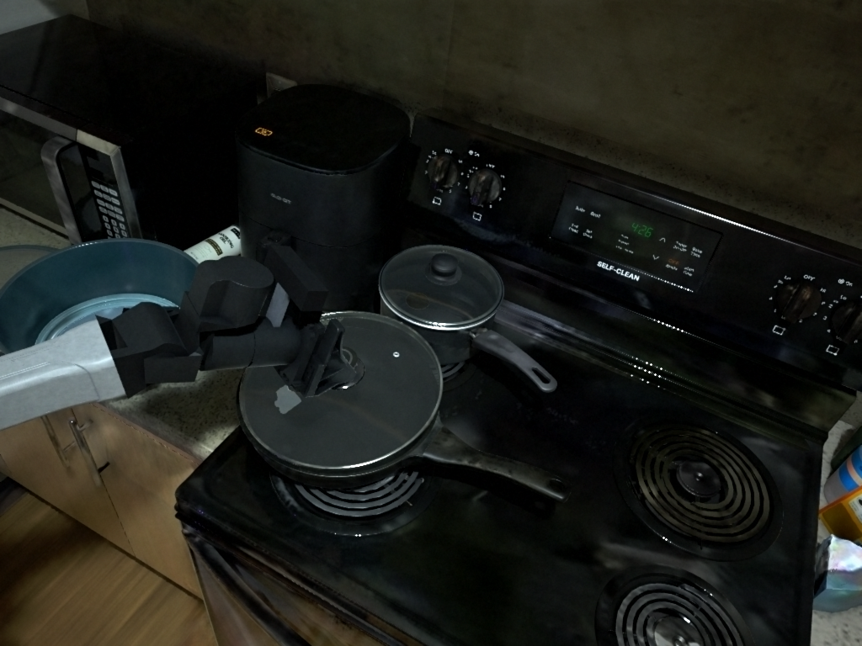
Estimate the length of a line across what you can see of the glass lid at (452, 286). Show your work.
Actual size ~ 19.6 cm
Endpoints: (378, 286), (504, 286)
Apparent size = 504 - 378 = 126 px
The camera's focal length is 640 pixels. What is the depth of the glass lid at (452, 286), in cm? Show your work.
Depth = focal length * actual size / apparent size = 640 * 19.6 / 126 = 99.6 cm
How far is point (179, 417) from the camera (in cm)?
95.8
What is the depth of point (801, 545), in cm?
85.0
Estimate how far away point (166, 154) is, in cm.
105.8
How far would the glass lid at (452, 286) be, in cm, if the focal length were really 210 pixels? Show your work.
Depth = focal length * actual size / apparent size = 210 * 19.6 / 126 = 32.7 cm
